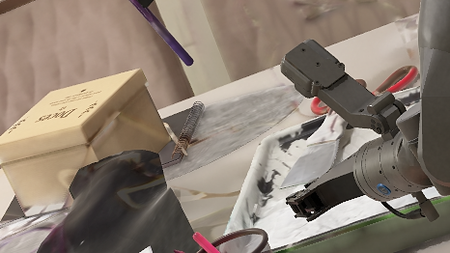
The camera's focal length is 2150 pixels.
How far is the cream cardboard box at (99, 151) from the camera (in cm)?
293.2
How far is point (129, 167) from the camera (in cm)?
276.7
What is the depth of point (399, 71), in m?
2.851
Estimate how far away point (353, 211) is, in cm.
238.0
